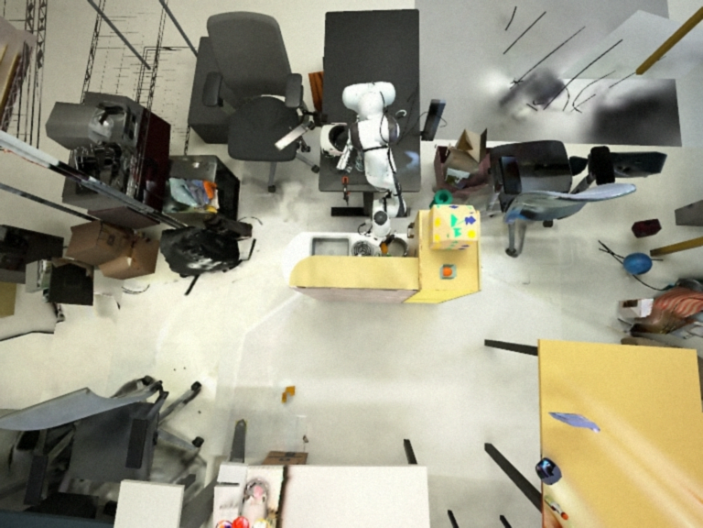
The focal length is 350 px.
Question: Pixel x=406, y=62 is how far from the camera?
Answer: 2.1 m

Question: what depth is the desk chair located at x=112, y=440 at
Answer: 2.1 m

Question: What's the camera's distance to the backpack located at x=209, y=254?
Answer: 2.4 m

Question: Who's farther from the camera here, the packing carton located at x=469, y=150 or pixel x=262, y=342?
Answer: pixel x=262, y=342

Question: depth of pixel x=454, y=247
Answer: 1.6 m

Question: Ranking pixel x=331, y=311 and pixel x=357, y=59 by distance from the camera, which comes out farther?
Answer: pixel x=331, y=311

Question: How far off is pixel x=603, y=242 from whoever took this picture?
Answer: 2.6 m

